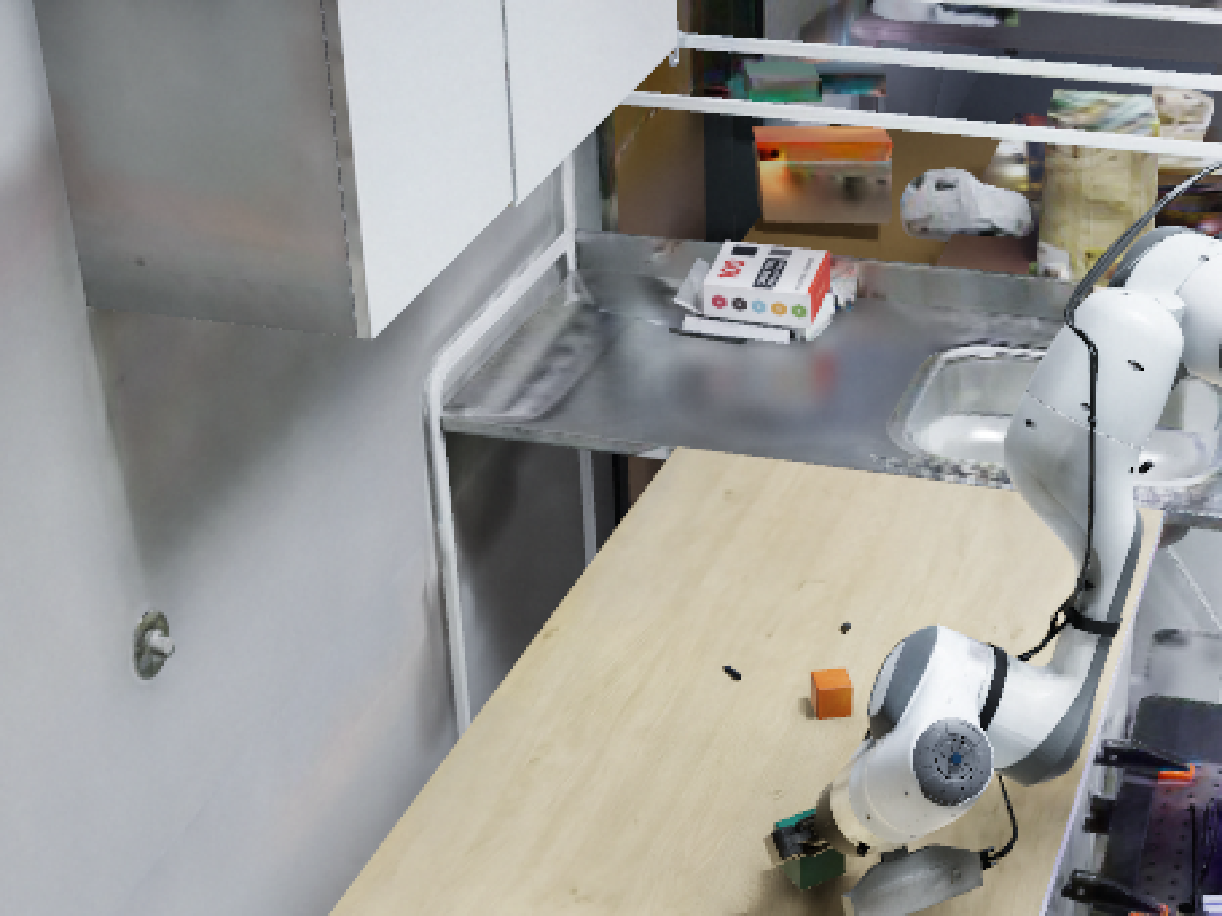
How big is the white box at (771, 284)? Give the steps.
Real span ~ 21.9 cm
Endpoints: (687, 276), (826, 290)
Span in pixels = sqrt((826 - 687)**2 + (290 - 276)**2) = 140 px
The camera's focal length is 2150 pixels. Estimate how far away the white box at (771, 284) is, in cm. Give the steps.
Distance from the camera = focal length * real span / span in pixels = 2150 * 21.9 / 140 = 336.3 cm
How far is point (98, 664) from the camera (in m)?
2.240
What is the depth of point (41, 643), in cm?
213.1
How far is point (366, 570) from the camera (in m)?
2.873
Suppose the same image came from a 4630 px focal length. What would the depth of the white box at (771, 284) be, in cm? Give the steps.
Distance from the camera = focal length * real span / span in pixels = 4630 * 21.9 / 140 = 724.3 cm
